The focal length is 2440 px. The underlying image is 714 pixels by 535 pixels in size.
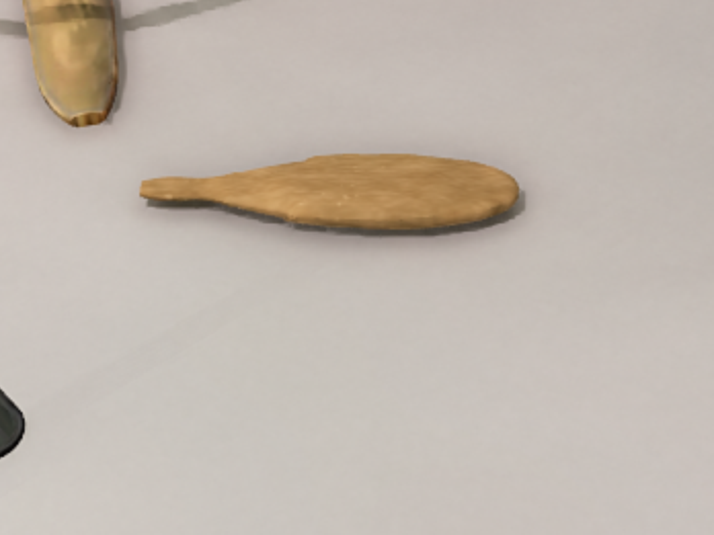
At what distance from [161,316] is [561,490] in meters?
0.126

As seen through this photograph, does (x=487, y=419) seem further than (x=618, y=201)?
No

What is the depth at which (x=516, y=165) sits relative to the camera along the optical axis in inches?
27.80

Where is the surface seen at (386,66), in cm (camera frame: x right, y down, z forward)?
(0.9, -6.1, 74.0)

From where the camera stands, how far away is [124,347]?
666 millimetres

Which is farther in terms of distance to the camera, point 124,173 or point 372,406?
point 124,173

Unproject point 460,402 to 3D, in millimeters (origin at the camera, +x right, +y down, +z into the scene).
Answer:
(27, 36, 644)

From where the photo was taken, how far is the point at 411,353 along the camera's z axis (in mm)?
657

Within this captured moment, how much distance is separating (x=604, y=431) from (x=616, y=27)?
162 mm

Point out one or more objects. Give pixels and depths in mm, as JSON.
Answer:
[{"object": "flat brown wooden paddle", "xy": [358, 177], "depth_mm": 694}]

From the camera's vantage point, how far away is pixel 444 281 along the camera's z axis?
67.5cm

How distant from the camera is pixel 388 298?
672 mm

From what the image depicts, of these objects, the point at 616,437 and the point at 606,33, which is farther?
the point at 606,33

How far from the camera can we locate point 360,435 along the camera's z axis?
25.13 inches

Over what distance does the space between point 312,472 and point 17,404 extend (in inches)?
3.33

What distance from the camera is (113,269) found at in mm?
688

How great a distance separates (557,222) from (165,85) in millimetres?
134

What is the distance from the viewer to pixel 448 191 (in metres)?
0.688
